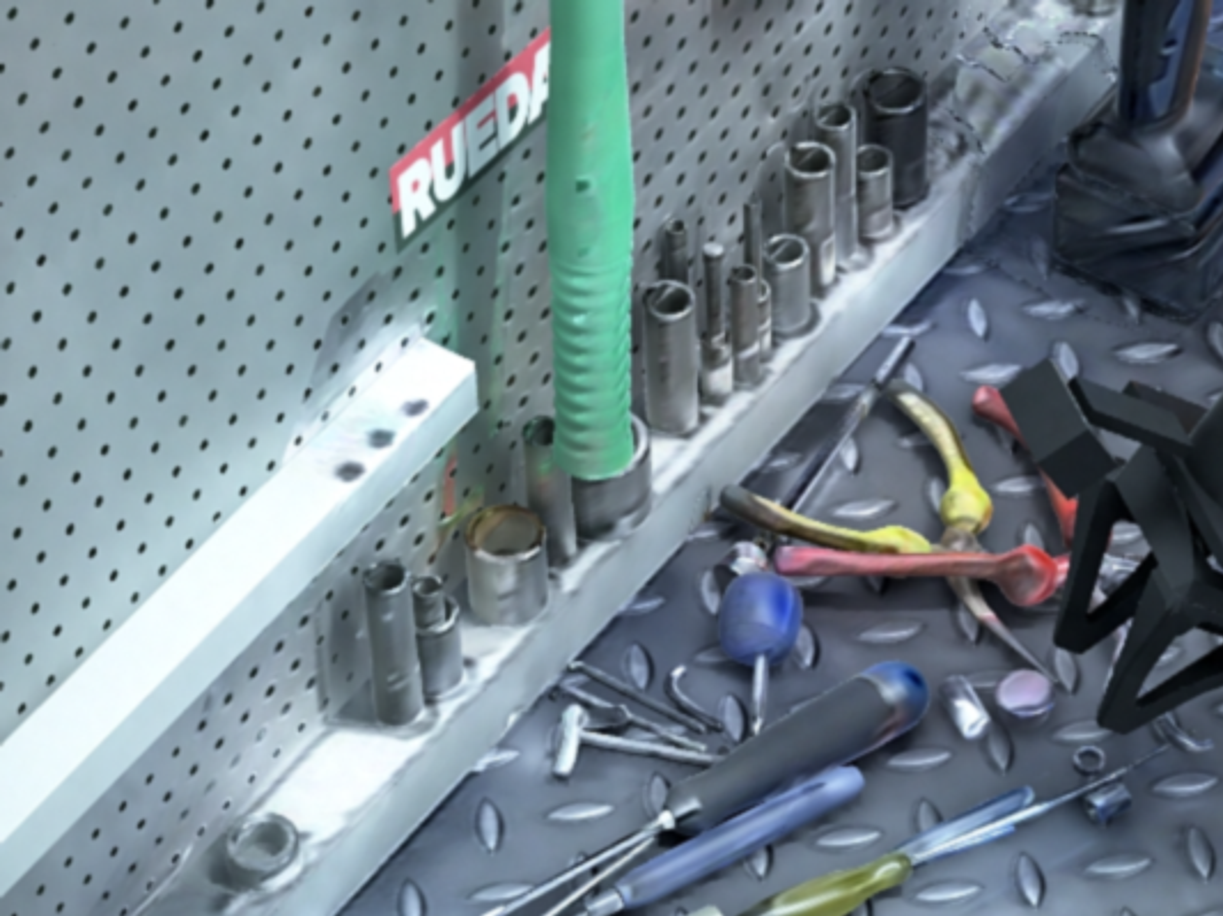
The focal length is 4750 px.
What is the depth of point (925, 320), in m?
2.021
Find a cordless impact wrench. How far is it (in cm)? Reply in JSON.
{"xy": [1166, 235], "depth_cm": 198.5}
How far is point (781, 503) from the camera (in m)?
1.933
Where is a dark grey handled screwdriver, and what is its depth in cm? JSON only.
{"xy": [863, 715], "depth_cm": 183.5}
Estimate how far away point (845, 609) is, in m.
1.906
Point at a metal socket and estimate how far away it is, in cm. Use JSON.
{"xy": [721, 386], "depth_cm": 193.1}
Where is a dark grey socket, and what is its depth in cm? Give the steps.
Location: (893, 113)
Opposite edges: (862, 134), (926, 136)
Size in the image = √((926 - 862)² + (136 - 134)²) = 64 px
Actual size ≈ 2.7 cm
Distance from the camera = focal length × actual size / size in the image = 4750 × 2.7 / 64 = 200.4 cm
